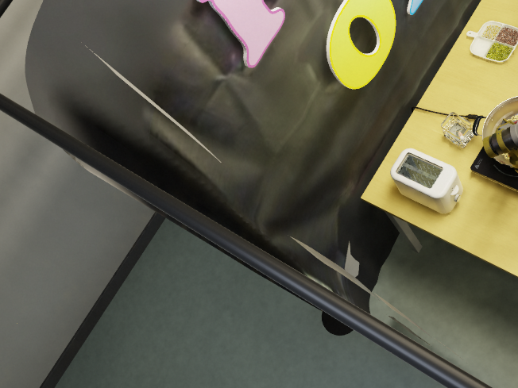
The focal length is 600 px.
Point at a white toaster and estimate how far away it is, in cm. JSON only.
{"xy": [434, 178], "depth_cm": 207.5}
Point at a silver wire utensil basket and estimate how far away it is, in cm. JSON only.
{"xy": [455, 140], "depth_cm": 220.5}
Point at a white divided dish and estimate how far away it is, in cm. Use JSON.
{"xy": [484, 47], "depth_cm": 234.6}
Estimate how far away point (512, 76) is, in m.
2.270
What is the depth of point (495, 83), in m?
2.284
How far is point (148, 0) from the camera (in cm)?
125.1
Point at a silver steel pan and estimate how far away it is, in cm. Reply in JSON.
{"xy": [489, 126], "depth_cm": 212.1}
